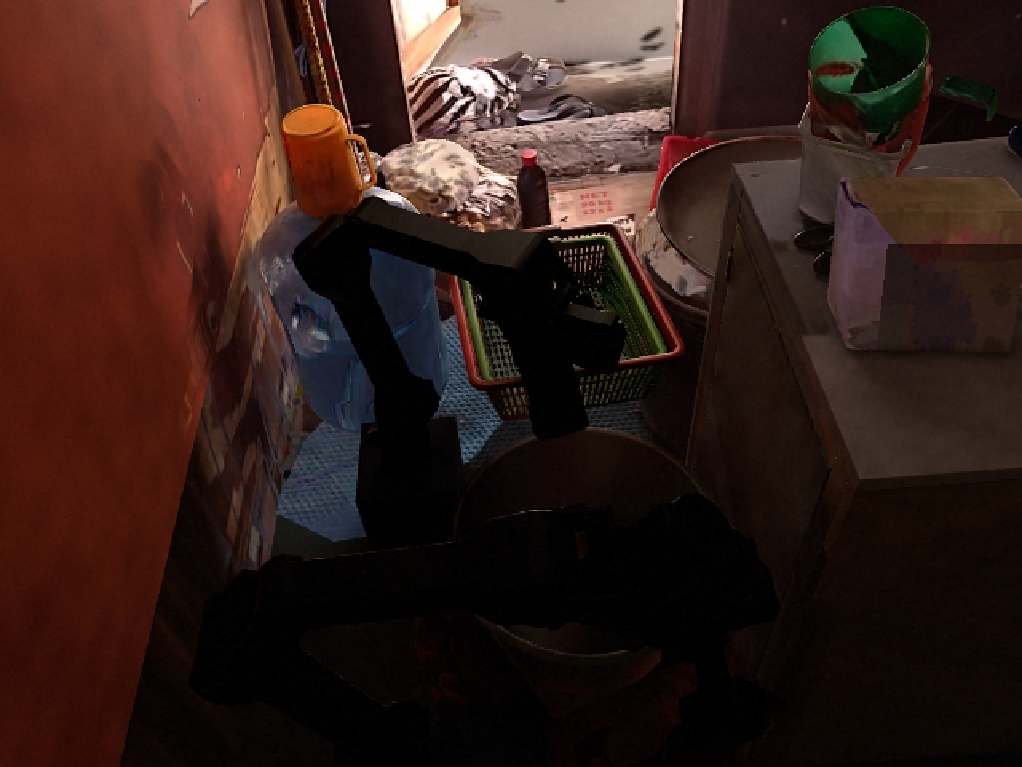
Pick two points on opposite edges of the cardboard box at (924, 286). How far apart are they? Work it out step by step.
Real span ≈ 14.2 cm
Endpoints: (924, 177), (924, 351)
Span in the image = 351 - 177 = 174 px
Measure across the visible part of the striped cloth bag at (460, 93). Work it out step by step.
Real span ≈ 12.2 cm
Endpoints: (453, 65), (467, 118)
Span in the image = √((467 - 453)² + (118 - 65)²) = 55 px
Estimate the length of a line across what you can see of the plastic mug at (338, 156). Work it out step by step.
Real span ≈ 11.4 cm
Endpoints: (289, 168), (368, 149)
Span in the image = √((368 - 289)² + (168 - 149)²) = 81 px
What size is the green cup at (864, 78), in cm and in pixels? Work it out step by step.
Real span ≈ 12.0 cm
Endpoints: (853, 145), (877, 6)
Span in the image = √((877 - 853)² + (145 - 6)²) = 141 px
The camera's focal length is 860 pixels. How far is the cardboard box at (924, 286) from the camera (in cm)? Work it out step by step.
Depth = focal length × real span / span in the image = 860 × 14.2 / 174 = 70.2 cm
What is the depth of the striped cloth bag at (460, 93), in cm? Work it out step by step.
Depth = focal length × real span / span in the image = 860 × 12.2 / 55 = 190.8 cm
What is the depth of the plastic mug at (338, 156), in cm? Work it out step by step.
Depth = focal length × real span / span in the image = 860 × 11.4 / 81 = 121.0 cm
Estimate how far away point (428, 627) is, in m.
1.199
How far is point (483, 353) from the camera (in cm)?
109.0
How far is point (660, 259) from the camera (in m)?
1.418
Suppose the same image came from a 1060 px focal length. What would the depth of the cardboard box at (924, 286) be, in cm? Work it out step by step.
Depth = focal length × real span / span in the image = 1060 × 14.2 / 174 = 86.5 cm
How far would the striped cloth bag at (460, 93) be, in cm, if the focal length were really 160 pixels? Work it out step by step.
Depth = focal length × real span / span in the image = 160 × 12.2 / 55 = 35.5 cm
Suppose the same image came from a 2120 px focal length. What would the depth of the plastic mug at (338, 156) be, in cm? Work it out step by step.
Depth = focal length × real span / span in the image = 2120 × 11.4 / 81 = 298.4 cm
